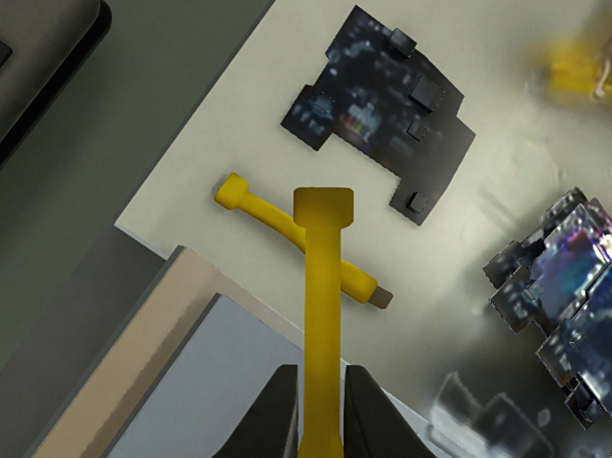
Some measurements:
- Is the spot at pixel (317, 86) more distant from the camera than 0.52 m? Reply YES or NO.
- NO
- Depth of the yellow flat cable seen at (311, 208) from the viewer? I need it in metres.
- Roughly 0.119 m
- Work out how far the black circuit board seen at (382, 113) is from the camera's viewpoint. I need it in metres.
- Roughly 0.228 m
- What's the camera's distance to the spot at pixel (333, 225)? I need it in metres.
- Roughly 0.119 m
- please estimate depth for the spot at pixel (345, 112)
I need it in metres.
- Roughly 0.224 m
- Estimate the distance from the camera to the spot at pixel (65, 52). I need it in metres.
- Roughly 0.817 m
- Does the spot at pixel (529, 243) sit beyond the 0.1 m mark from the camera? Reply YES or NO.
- YES
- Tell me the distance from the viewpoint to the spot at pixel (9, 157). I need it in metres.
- Roughly 0.874 m
